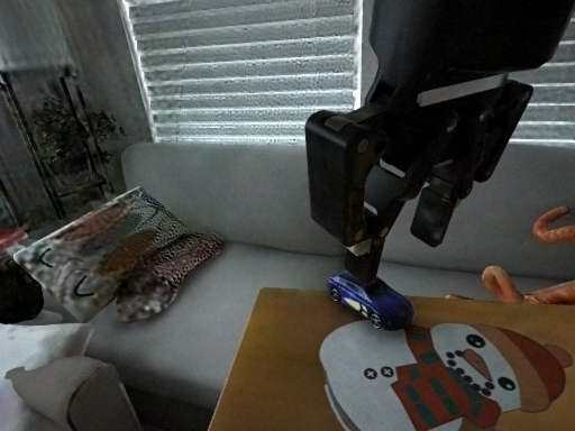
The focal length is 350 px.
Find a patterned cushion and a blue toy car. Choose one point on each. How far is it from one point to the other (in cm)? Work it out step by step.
Patterned cushion: at (131, 222), depth ≈ 115.7 cm
Blue toy car: at (392, 303), depth ≈ 24.5 cm
Offset across the image ≈ 59.1 cm
Depth offset = 115.7 − 24.5 = 91.2 cm
Straight-line distance = √(offset across the image² + depth offset²) = √(59.1² + 91.2²) = 108.7 cm
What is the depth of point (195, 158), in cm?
128.8
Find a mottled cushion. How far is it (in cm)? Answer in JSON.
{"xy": [134, 286], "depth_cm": 102.9}
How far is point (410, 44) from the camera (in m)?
0.130
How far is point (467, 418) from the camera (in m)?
0.190
